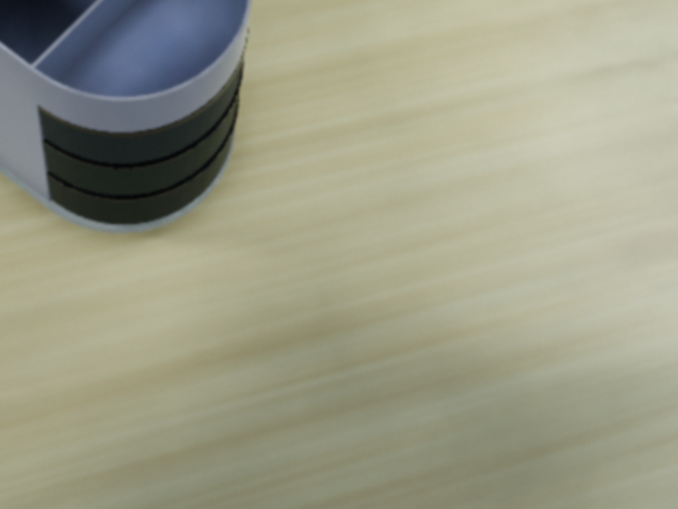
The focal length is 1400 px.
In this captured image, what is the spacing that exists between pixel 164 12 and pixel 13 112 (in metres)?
0.06

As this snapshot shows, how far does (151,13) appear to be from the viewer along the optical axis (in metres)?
0.45

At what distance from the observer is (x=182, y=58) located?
44.7cm

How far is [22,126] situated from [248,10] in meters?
0.09

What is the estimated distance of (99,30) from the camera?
1.449ft

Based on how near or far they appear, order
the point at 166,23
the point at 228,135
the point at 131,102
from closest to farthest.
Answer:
1. the point at 131,102
2. the point at 166,23
3. the point at 228,135

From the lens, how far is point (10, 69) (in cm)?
42.7

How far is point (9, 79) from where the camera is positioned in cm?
43.5

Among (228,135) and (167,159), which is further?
(228,135)

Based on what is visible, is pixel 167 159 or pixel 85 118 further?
pixel 167 159

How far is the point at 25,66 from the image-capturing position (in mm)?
417

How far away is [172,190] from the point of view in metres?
0.49

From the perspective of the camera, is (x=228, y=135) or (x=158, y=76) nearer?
(x=158, y=76)

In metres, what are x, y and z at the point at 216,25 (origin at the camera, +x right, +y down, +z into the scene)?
(-0.039, -0.074, 0.453)

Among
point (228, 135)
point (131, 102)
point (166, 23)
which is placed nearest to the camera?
point (131, 102)

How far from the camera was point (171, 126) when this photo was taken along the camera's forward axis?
44.1 cm

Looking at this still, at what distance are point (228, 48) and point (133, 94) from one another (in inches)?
1.36

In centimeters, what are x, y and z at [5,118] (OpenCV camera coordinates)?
(-11.0, -4.5, 46.5)

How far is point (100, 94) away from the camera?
438 millimetres

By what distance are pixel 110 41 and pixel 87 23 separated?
16mm

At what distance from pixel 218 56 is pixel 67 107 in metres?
0.05

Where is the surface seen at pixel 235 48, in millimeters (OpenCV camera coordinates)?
(-32, -63, 433)

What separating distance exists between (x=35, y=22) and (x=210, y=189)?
8.5 centimetres
